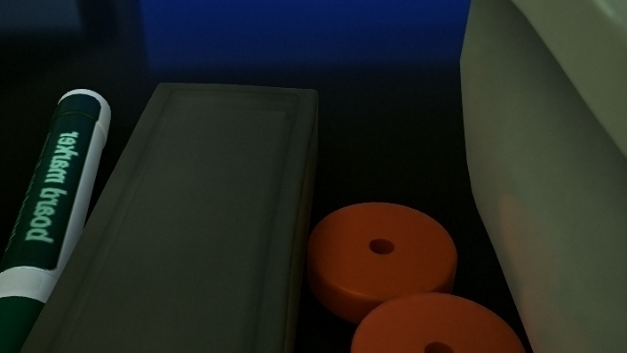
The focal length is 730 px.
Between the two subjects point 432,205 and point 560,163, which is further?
point 432,205

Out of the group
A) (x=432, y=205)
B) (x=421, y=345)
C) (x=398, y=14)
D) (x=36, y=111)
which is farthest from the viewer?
(x=398, y=14)

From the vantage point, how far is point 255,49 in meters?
0.294

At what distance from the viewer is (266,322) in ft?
0.456

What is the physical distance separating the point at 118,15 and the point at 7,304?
0.197 m

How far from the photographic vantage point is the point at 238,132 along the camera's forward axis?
195 millimetres

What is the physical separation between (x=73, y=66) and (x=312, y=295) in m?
0.154

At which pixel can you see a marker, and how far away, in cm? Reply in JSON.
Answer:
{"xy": [73, 151], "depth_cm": 20.3}

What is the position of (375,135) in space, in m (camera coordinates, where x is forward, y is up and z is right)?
(0.242, 0.014, 0.020)

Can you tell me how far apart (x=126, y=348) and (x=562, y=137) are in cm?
8.4

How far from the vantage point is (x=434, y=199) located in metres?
0.214

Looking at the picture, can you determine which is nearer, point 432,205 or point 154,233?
point 154,233

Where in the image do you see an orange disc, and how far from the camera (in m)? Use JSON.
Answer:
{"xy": [384, 261], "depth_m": 0.175}

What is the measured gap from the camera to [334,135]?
0.242 meters

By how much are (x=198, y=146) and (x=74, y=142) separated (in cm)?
4.2

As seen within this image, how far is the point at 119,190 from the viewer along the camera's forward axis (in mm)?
173

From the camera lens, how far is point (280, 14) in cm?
32.2

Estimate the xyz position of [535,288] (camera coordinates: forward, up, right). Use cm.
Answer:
(12.0, -1.8, 3.6)

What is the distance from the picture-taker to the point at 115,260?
0.502 ft
